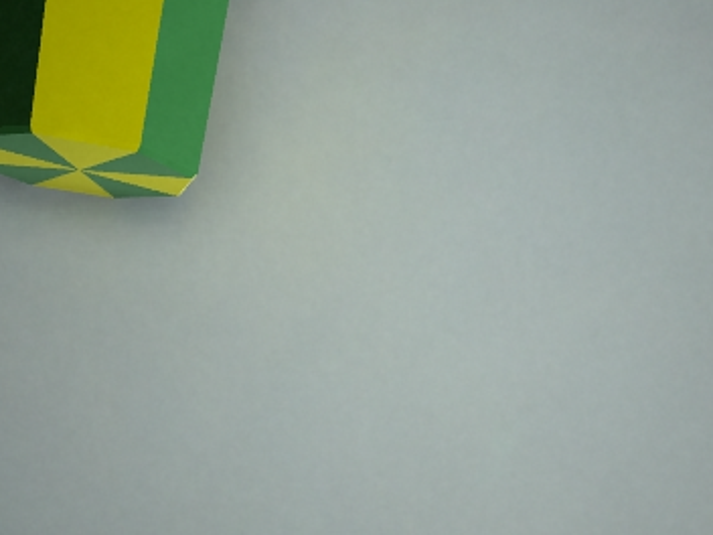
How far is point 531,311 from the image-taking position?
0.156 meters

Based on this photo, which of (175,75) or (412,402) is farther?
(412,402)

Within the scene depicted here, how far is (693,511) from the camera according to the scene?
14.9 cm

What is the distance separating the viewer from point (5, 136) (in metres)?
0.115

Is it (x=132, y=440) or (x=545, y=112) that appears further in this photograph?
(x=545, y=112)

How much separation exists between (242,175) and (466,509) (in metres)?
0.078

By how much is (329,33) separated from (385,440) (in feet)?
0.288

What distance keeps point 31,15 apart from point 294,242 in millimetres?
61

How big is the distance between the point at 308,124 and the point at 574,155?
59mm

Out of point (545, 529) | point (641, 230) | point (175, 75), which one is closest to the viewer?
point (175, 75)

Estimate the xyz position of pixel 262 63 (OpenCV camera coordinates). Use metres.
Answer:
(-0.020, -0.043, 0.163)

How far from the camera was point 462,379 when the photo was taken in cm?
15.0

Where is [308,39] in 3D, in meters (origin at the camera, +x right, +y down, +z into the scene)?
(-0.010, -0.049, 0.167)

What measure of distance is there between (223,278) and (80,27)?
52mm

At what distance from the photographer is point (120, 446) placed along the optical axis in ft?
0.448

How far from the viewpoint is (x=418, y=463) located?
5.65 inches

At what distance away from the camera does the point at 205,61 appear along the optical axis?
0.130 metres

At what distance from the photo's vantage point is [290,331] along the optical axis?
0.483 ft

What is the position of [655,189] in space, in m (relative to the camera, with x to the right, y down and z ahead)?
(0.068, -0.018, 0.170)

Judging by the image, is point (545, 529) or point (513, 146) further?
point (513, 146)

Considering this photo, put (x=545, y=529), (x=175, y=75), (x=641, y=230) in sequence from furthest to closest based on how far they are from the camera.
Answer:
(x=641, y=230) → (x=545, y=529) → (x=175, y=75)

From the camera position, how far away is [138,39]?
0.387 ft

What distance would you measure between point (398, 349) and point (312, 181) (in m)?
0.038
